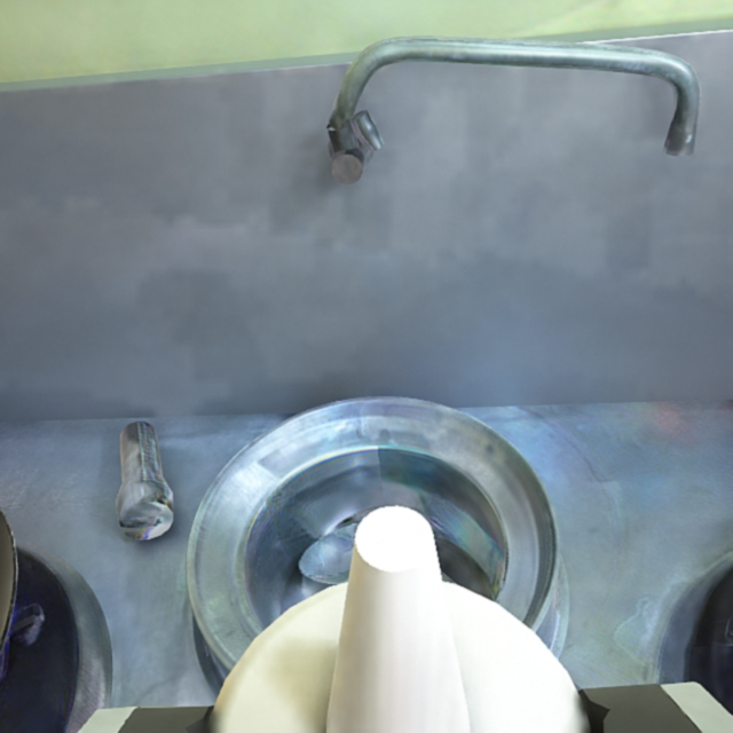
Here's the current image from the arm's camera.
- Give me the depth of the silver cylinder near column 147, row 510. I need it in inches. No need to be exact. Answer in JSON.
- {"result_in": 25}
- is the camera less than 20 inches away from pixel column 329, row 370
Answer in JSON.
- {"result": false}
- Let me know the depth of pixel column 84, row 728. I need it in inches. No need to be exact. Answer in JSON.
- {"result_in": 3}
- Is the distance from the camera to pixel column 85, row 444 greater than the distance to the metal tap near column 351, row 156? Answer in JSON.
- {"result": true}
